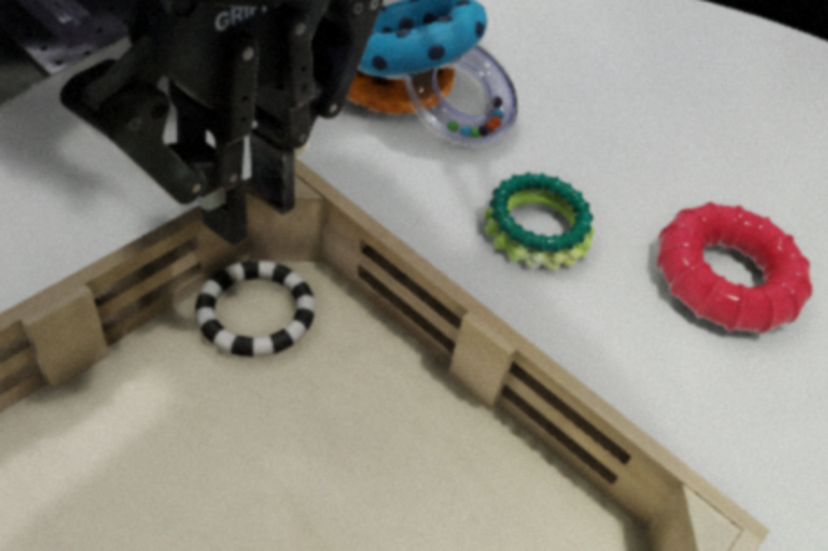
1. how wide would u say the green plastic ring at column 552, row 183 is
The physical width of the green plastic ring at column 552, row 183 comes out to 62 mm.
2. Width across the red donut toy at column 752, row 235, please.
A grasp on the red donut toy at column 752, row 235 requires a jaw opening of about 93 mm.
